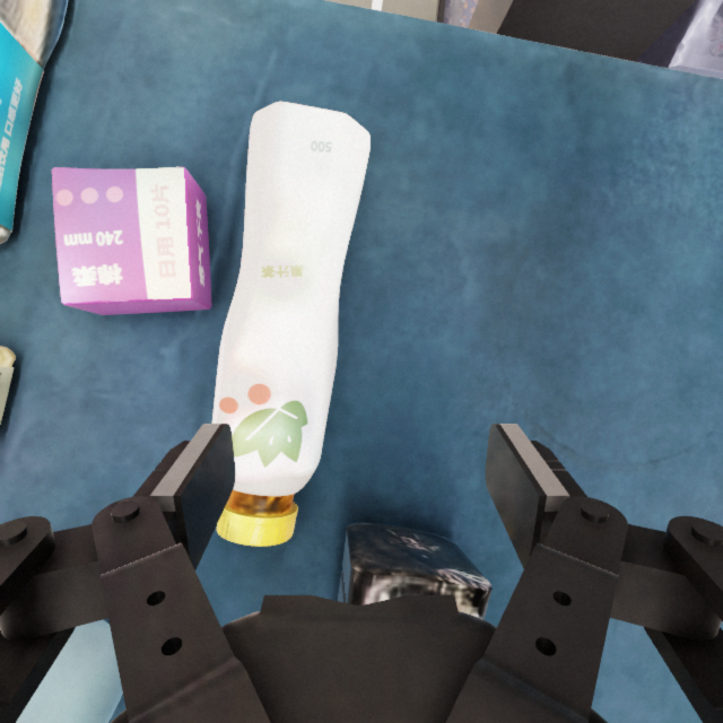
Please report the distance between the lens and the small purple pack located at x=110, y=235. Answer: 0.220 meters
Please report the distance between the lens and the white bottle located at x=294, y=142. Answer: 0.209 meters
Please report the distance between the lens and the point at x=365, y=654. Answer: 0.061 meters
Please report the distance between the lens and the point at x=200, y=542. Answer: 0.107 meters
